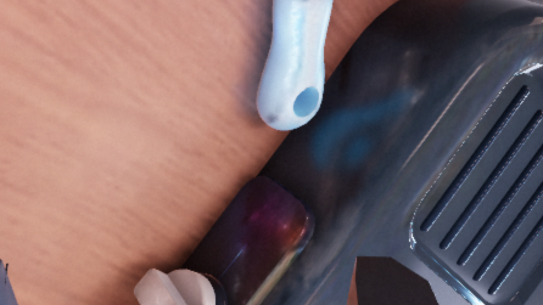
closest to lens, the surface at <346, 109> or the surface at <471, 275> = The surface at <346, 109>
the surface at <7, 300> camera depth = 11cm
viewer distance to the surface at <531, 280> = 29cm
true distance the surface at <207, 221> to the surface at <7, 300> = 13cm
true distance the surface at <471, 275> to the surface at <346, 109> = 9cm
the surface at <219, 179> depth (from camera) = 23cm
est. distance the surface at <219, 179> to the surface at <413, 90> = 7cm
